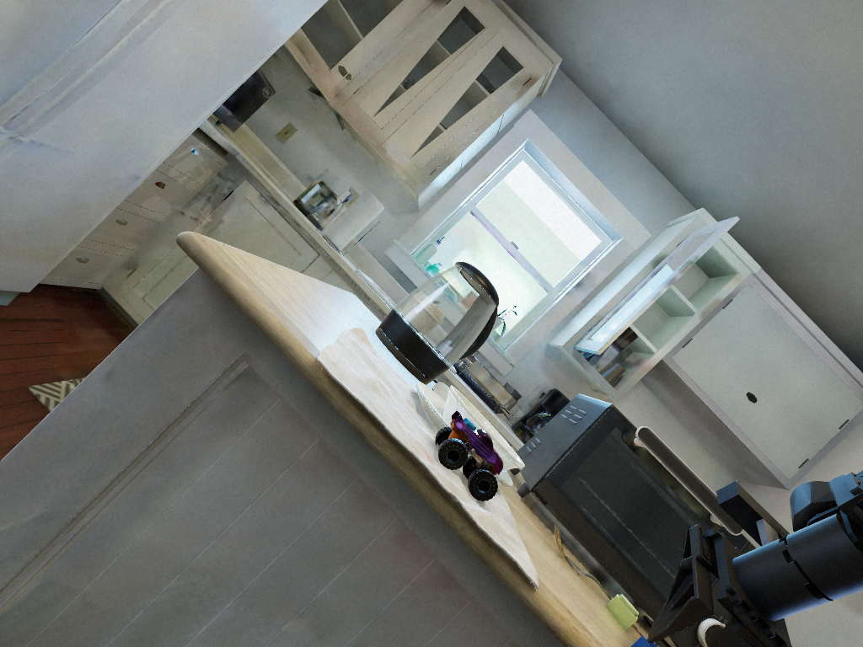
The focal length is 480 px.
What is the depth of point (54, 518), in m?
0.424
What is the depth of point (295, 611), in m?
0.437
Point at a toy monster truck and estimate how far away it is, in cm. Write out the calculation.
Pixel: (458, 435)
Edge pixels: (444, 427), (497, 483)
Size in the image = √((497 − 444)² + (483 − 427)²) = 77 px
Real size ≈ 7.6 cm
Depth = focal length × real size / size in the image = 480 × 7.6 / 77 = 47.4 cm
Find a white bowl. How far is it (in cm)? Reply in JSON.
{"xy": [487, 426], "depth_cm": 67.1}
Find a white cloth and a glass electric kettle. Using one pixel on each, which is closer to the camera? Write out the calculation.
White cloth: at (499, 525), depth ≈ 42.5 cm
Glass electric kettle: at (458, 305), depth ≈ 83.1 cm
Compare the depths: 42.5 < 83.1
Closer: white cloth
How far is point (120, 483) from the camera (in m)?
0.428
